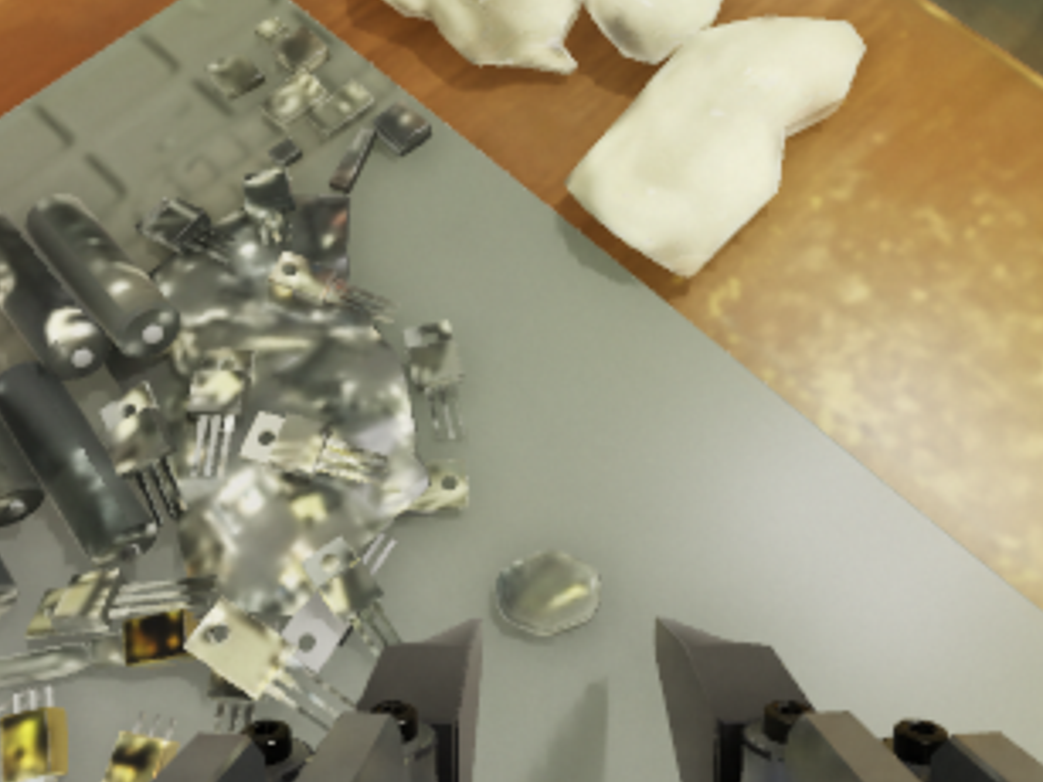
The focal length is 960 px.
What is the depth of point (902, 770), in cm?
8.2
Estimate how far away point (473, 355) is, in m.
0.214
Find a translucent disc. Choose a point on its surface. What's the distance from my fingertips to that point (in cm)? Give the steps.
Where the fingertips would meet: at (568, 627), depth ~ 17.0 cm
Translucent disc: at (528, 600), depth ~ 18.7 cm
Ahead = object depth - fingertip depth = 18.7 - 17.0 = 1.7 cm
Right of the fingertips ~ -0.7 cm
Down from the fingertips ~ -0.2 cm
Total distance = sqrt(ahead**2 + right**2 + down**2) = sqrt(1.7**2 + (-0.7)**2 + (-0.2)**2) = 1.8 cm
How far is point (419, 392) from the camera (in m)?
0.210
